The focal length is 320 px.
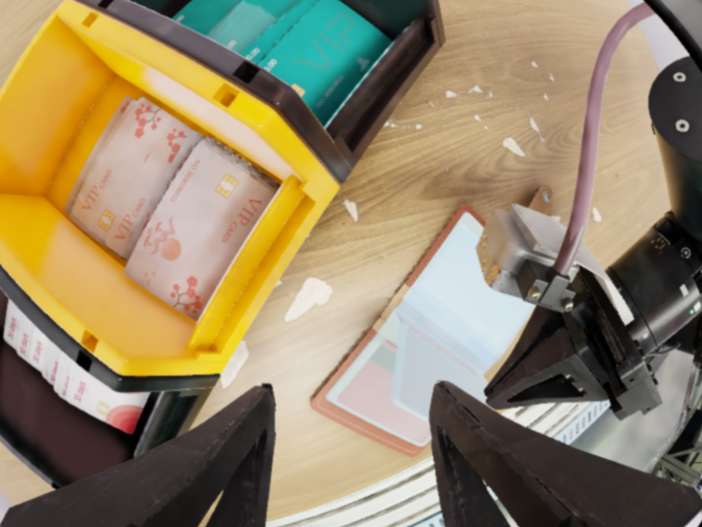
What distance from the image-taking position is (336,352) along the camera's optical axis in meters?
0.200

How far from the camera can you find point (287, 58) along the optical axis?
15.4 centimetres

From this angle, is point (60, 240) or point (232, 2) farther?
point (232, 2)

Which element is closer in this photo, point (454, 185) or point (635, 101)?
point (454, 185)

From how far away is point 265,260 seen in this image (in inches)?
6.01

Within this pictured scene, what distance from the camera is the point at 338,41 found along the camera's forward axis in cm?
16.1

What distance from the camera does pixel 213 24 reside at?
0.491 ft

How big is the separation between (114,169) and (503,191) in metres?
0.262

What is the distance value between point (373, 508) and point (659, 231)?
29.9 centimetres

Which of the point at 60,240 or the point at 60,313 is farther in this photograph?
the point at 60,240

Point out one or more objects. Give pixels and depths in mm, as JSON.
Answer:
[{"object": "white credit card", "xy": [194, 140], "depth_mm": 155}, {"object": "yellow bin", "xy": [34, 150], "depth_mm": 112}, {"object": "green credit card", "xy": [251, 54], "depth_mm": 151}]

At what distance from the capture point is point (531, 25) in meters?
0.203

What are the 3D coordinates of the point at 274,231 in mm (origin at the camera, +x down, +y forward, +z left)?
(-15, 149, 37)

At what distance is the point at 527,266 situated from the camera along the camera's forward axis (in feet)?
0.374

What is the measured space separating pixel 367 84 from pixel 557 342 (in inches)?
6.37

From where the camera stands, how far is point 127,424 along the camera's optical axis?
0.542ft

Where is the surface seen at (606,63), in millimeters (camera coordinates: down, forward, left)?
(-80, 80, -104)

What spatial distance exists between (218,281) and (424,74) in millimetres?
189
